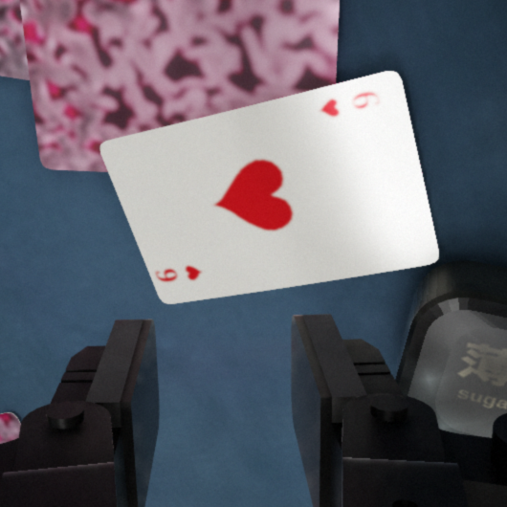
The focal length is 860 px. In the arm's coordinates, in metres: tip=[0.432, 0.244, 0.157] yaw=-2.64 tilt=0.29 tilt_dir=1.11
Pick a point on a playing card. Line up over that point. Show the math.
Playing card: at (293, 209)
Where the gripper would land: (303, 183)
Offset right in the image: about -0.003 m
Offset up in the image: about -0.009 m
Image right, in the arm's axes = (cos(yaw), sin(yaw)) = (cos(-2.64), sin(-2.64)) = (-0.877, -0.481)
Image up, in the arm's axes = (-sin(yaw), cos(yaw)) = (0.481, -0.877)
Move = offset right * image right + offset up * image up = -0.003 * (-0.877, -0.481) + (-0.009) * (0.481, -0.877) = (-0.002, 0.009) m
Goal = tip + move = (0.432, 0.244) + (-0.002, 0.009) = (0.430, 0.253) m
Length of the move = sqrt((-0.002)^2 + 0.009^2) = 0.009 m
Lined up already (within 0.02 m)? 0.009 < 0.02, so yes
